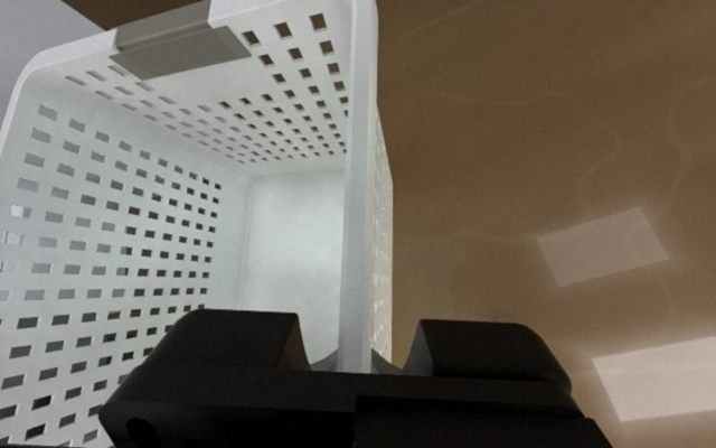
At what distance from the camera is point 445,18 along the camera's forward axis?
2.228 feet

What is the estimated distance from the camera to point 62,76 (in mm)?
202

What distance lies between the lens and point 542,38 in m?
0.595

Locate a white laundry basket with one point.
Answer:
(329, 276)

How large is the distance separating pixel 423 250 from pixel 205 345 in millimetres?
585

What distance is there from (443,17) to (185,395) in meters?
0.862

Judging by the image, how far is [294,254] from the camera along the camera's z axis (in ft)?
1.229

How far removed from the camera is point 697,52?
1.640 ft

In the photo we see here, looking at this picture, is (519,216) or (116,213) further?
(519,216)

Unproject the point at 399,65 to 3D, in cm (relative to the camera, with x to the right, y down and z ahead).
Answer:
(10.4, -39.4, 69.9)

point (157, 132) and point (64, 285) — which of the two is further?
point (157, 132)

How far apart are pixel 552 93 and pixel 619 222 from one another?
0.280 metres

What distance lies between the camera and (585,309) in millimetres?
490

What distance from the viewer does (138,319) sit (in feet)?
0.850

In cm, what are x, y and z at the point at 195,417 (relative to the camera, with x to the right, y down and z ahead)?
(-2.0, 2.3, 3.4)

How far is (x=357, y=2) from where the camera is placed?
12.9 centimetres

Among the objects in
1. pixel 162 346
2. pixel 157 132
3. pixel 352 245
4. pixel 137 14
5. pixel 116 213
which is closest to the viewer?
pixel 162 346

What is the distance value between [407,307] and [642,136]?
53.4 centimetres
